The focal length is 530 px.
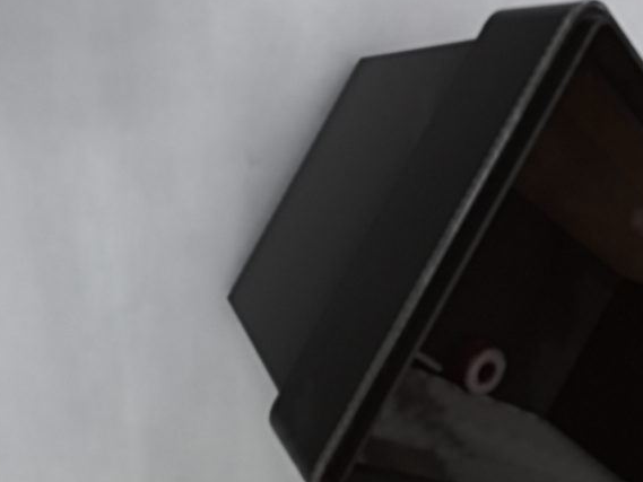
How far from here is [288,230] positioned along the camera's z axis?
26.2 cm

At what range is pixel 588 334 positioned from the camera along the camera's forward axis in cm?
45.2

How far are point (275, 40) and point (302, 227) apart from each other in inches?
3.75

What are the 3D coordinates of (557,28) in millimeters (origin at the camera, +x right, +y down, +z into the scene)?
(70, -63, 152)

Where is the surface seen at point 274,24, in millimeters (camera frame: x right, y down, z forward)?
(-23, -106, 262)

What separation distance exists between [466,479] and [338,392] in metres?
0.093

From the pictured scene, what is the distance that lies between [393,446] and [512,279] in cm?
21.6

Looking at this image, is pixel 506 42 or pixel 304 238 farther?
pixel 304 238

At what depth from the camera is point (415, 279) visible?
0.514 feet

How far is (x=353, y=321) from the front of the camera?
0.563ft

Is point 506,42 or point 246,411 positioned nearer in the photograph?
point 506,42

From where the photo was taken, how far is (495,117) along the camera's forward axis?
15.8 centimetres

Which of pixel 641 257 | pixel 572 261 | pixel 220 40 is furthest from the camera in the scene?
pixel 572 261

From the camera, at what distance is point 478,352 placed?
368 millimetres

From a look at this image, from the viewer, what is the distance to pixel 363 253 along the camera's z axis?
182mm

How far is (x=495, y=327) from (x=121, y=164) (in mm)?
284

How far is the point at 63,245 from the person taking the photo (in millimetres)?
250
